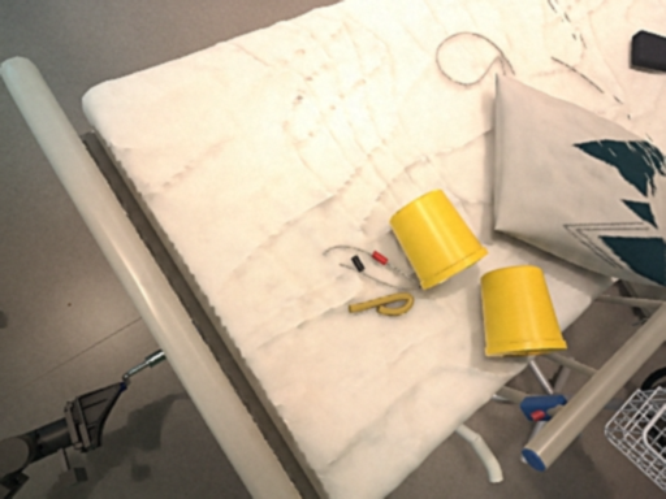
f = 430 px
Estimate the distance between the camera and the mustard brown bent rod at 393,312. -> 75.5 cm.
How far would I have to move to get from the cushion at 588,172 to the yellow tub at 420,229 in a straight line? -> 34.4 cm.
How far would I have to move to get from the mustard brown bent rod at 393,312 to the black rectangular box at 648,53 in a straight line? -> 97.4 cm.
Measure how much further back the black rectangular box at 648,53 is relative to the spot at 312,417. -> 39.2 cm.
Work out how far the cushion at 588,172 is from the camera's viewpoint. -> 78.3 cm.
